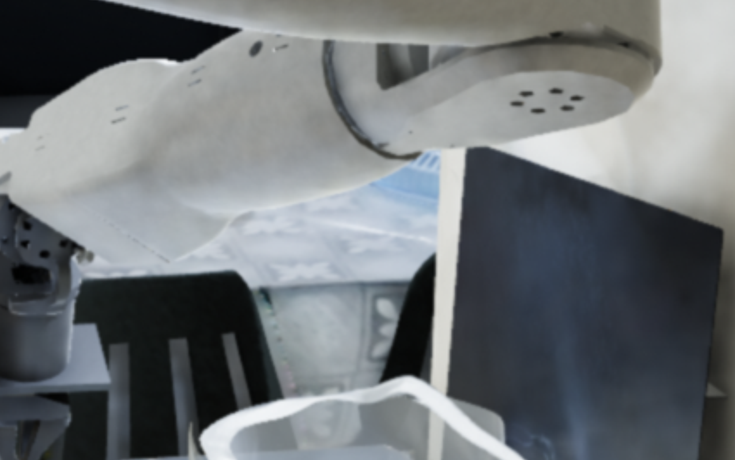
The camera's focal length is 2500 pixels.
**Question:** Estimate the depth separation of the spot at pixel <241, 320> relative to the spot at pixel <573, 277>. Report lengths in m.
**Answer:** 1.64

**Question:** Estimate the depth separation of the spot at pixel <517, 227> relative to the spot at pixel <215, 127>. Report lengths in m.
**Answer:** 0.38

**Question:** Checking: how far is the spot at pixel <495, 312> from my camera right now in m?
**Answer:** 1.79

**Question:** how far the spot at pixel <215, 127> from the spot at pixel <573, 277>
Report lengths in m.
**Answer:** 0.37

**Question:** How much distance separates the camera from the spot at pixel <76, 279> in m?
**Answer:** 1.60

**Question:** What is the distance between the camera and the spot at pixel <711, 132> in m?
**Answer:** 1.50

